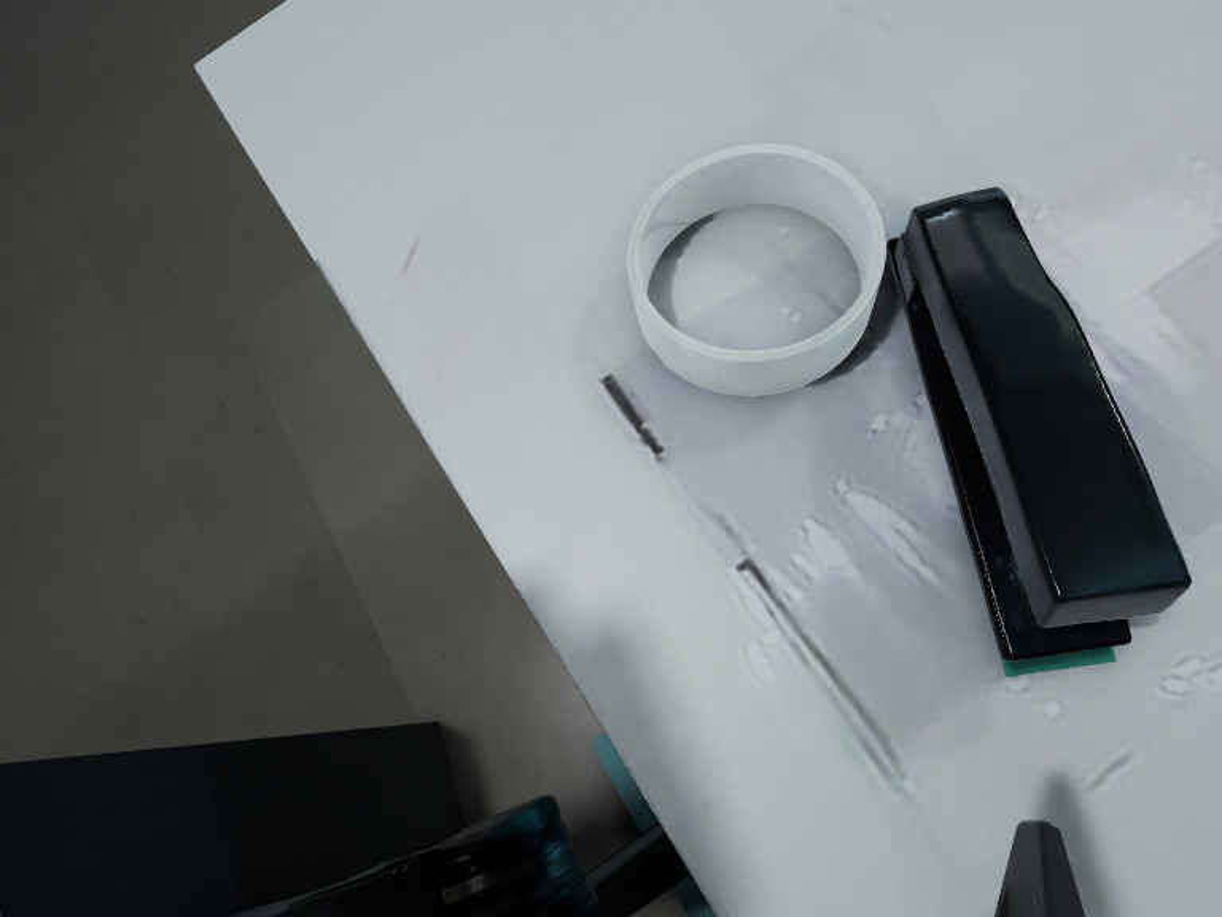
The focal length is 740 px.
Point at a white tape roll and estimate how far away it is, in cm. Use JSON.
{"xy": [863, 236], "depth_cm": 29.0}
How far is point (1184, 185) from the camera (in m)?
0.29
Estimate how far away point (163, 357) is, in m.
1.31
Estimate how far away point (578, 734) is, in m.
0.99
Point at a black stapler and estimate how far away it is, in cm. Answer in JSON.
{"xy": [1060, 478], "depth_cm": 21.2}
